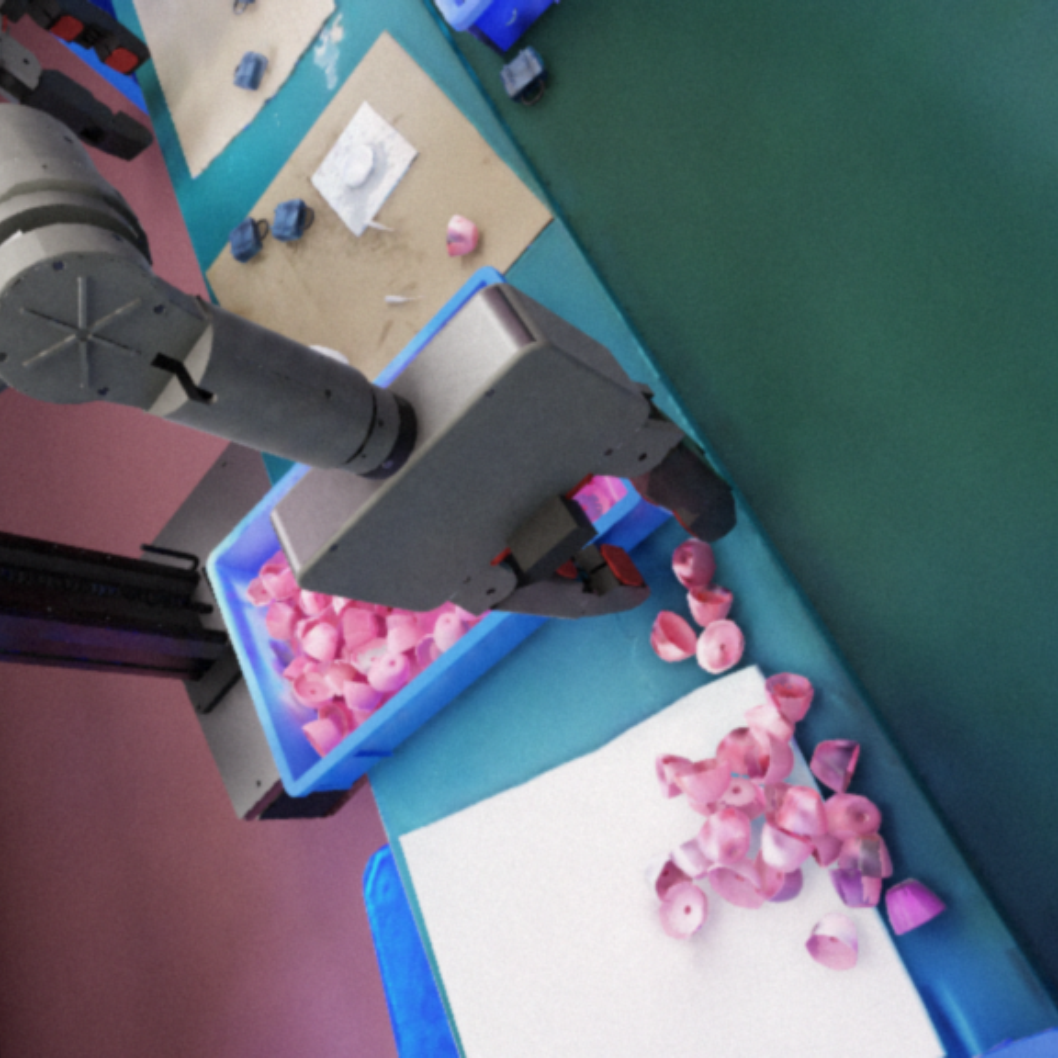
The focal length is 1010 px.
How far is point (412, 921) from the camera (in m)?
1.16
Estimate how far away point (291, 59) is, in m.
1.18
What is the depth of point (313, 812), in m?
1.52
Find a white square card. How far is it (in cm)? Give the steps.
Position in the image: (392, 153)
Edges: (332, 208), (392, 127)
Size in pixels = sqrt((392 - 332)^2 + (208 - 127)^2) = 101 px
Actual size: about 10.4 cm
Depth = focal length * actual size / size in pixels = 1010 * 10.4 / 101 = 104.0 cm
